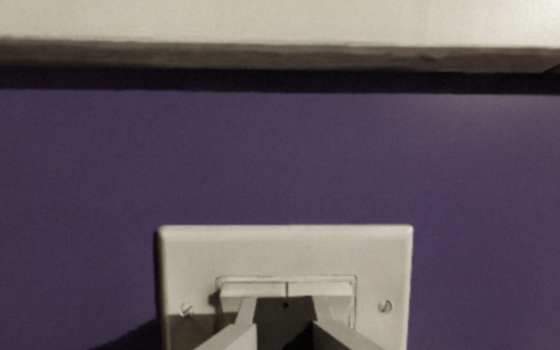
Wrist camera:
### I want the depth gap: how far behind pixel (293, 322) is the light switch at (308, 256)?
By about 4.5 cm.

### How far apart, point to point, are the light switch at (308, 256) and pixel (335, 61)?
9.0 cm or so.

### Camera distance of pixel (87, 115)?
It's about 11.5 cm away.

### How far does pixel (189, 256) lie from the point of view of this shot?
Estimated at 11.1 cm.

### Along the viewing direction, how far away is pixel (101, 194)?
11.7 cm, roughly.

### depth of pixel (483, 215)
I'd say 11.4 cm.

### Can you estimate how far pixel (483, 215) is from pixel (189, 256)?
Roughly 14.8 cm in a straight line.

